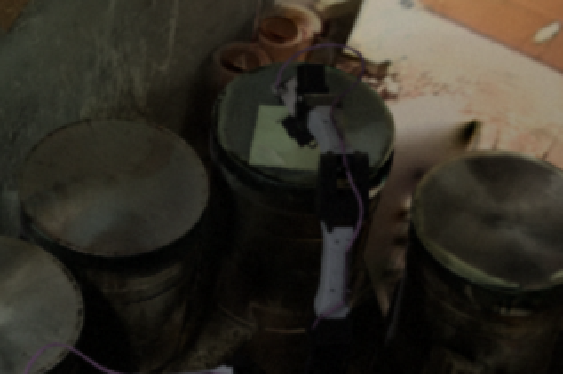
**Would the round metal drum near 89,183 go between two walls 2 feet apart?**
yes

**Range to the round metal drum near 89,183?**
about 15.2 feet

